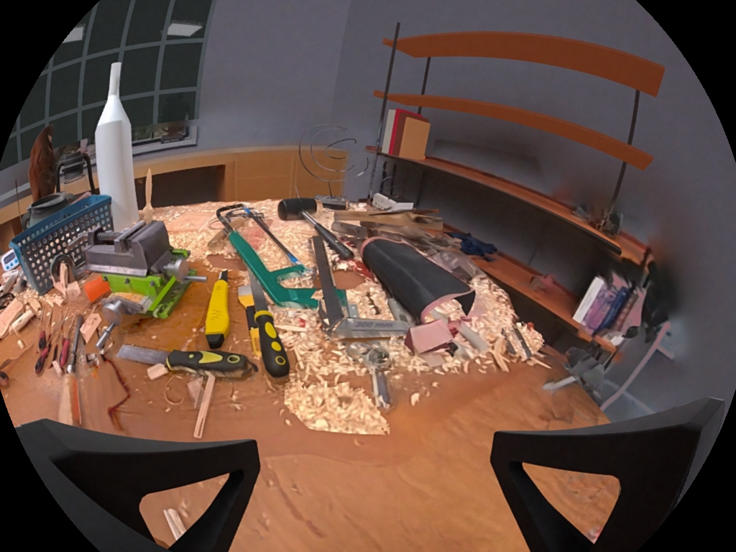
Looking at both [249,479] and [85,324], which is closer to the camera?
[249,479]

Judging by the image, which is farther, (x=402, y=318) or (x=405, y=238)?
(x=405, y=238)

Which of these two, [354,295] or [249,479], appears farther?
[354,295]

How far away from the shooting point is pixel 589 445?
0.04 meters

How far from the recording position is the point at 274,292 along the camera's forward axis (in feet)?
1.26

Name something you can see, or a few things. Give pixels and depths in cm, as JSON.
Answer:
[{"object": "black rubber mallet", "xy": [309, 210], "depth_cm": 65.7}, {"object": "lantern", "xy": [81, 187], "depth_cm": 43.7}, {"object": "wooden handled chisel", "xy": [80, 324], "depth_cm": 23.3}, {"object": "bench vise", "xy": [157, 290], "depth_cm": 29.8}]

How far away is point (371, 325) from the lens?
1.177 feet

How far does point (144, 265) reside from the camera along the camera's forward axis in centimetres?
28.2

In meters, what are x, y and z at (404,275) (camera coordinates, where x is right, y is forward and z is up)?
(0.055, 0.402, 0.001)

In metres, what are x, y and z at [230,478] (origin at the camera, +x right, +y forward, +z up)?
(-0.047, 0.063, -0.069)

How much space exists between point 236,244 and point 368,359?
1.120 feet

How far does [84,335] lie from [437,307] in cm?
56.3

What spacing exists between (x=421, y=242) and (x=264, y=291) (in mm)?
379

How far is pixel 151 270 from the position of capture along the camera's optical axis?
294 mm

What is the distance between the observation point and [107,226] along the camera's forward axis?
409mm

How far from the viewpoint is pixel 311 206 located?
66.0 cm

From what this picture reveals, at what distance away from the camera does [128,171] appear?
45.0 cm

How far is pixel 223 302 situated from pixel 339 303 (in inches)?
6.85
